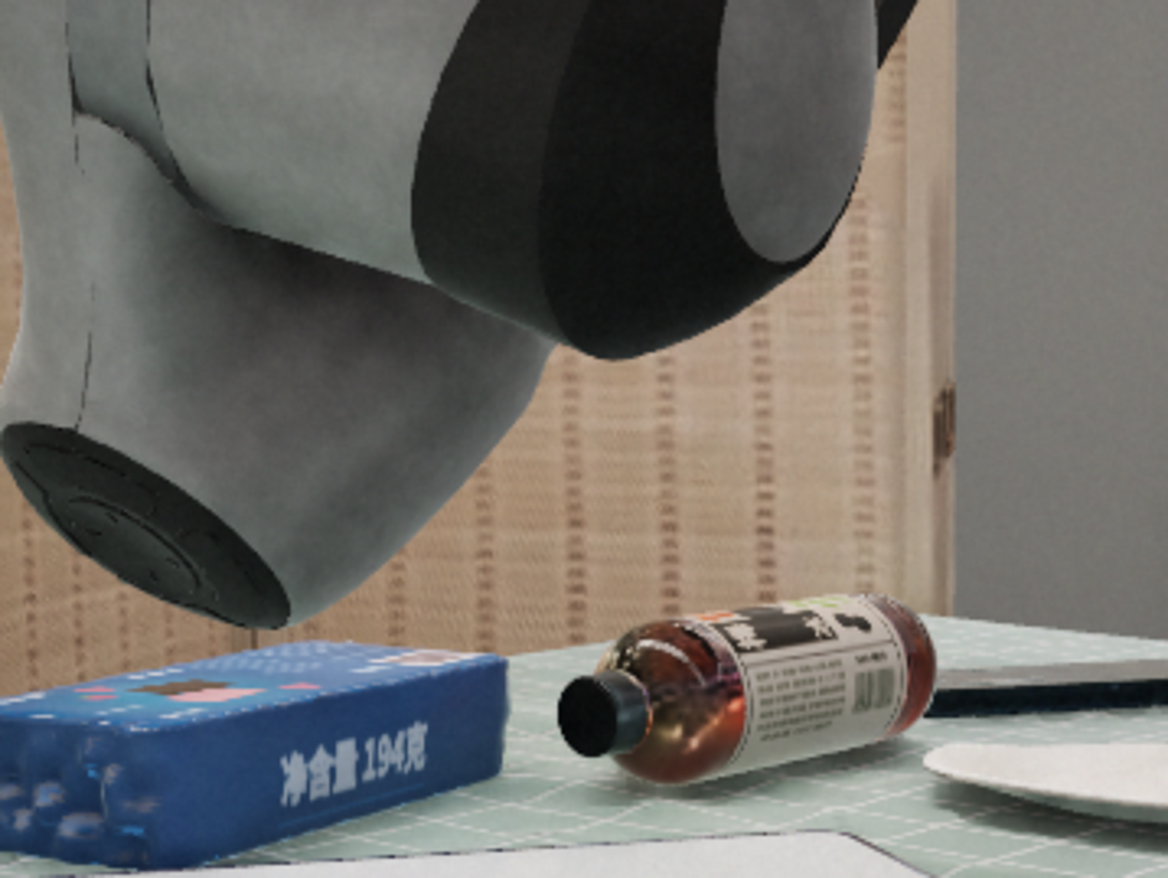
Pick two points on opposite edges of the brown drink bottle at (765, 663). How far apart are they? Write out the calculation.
Real size ≈ 6.2 cm
Edges: (755, 607), (784, 763)
Apparent size = √((784 − 755)² + (763 − 607)²) = 159 px
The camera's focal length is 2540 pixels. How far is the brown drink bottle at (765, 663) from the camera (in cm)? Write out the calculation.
Depth = focal length × real size ÷ apparent size = 2540 × 6.2 ÷ 159 = 99.0 cm
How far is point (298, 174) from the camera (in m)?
0.452
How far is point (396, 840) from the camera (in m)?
0.865
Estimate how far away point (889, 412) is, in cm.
155.0
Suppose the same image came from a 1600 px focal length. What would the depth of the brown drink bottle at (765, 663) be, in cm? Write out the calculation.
Depth = focal length × real size ÷ apparent size = 1600 × 6.2 ÷ 159 = 62.4 cm
